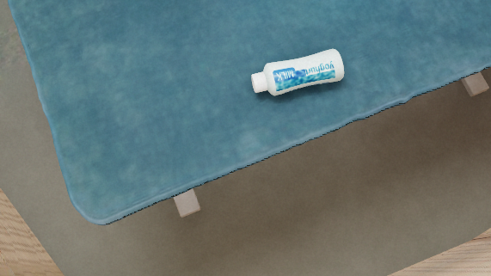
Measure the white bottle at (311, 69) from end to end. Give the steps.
Physical size ≈ 15.0 cm
Opposite edges: (266, 80), (342, 62)
Size in the image = √((342 − 266)² + (80 − 62)²) = 78 px
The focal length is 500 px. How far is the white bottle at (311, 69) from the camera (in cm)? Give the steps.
Depth = focal length × physical size / size in the image = 500 × 15.0 / 78 = 96.2 cm
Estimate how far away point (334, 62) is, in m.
0.95
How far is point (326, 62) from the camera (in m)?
0.95
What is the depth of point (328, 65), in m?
0.95
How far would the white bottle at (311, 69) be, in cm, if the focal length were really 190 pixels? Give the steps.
Depth = focal length × physical size / size in the image = 190 × 15.0 / 78 = 36.5 cm
